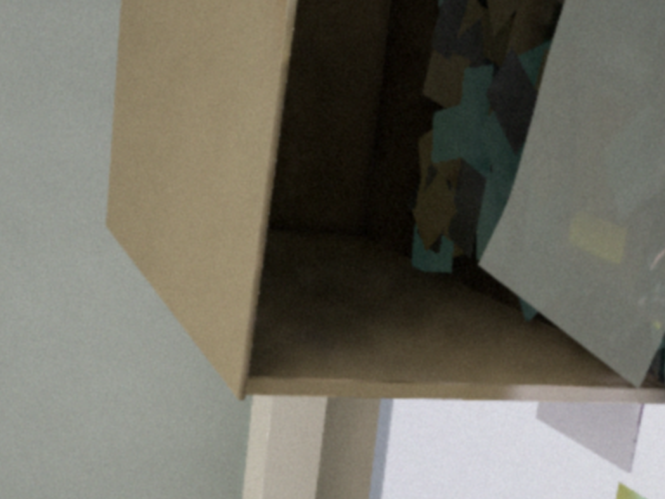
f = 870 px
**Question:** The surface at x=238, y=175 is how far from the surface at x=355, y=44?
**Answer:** I'd say 0.295 m.

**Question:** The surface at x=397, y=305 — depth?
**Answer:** 0.359 m or so.

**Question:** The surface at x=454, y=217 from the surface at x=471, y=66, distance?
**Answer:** I'd say 0.070 m.

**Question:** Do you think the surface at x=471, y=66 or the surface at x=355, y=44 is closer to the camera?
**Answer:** Should be the surface at x=471, y=66.

